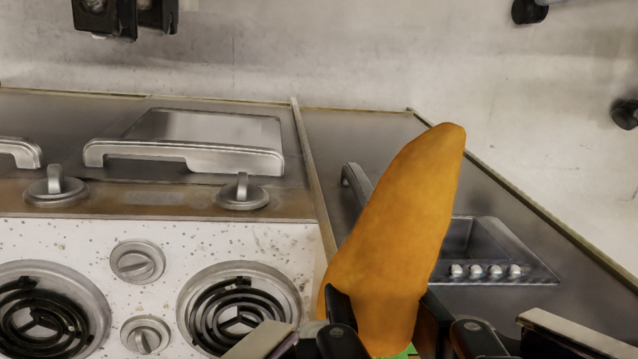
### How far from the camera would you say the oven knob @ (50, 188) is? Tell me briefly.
The depth of the oven knob @ (50, 188) is 0.411 m.

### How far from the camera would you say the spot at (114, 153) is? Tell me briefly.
The depth of the spot at (114, 153) is 0.501 m.

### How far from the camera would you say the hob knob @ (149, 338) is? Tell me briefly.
The depth of the hob knob @ (149, 338) is 0.443 m.

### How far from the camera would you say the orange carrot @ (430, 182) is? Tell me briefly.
The depth of the orange carrot @ (430, 182) is 0.118 m.

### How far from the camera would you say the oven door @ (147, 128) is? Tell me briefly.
The depth of the oven door @ (147, 128) is 0.693 m.

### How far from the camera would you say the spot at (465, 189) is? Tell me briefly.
The depth of the spot at (465, 189) is 0.552 m.

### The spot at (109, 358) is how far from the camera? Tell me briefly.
The camera is separated from the spot at (109, 358) by 0.462 m.

